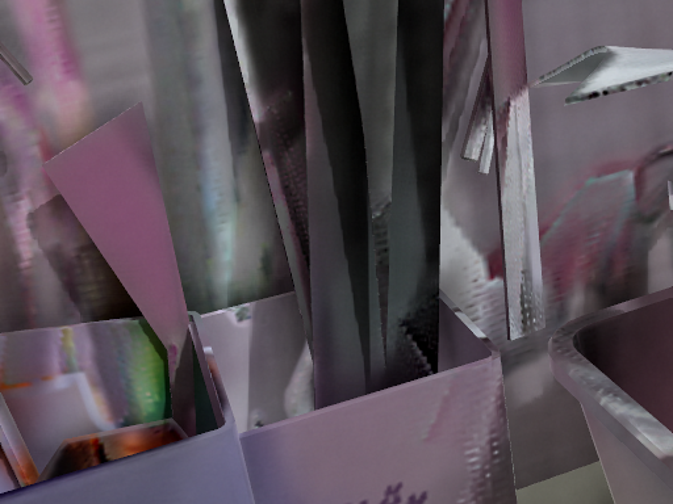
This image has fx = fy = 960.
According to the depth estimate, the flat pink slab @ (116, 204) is 25 centimetres from the camera.
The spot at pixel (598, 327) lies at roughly 28 centimetres from the camera.
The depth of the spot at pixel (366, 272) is 25 centimetres.
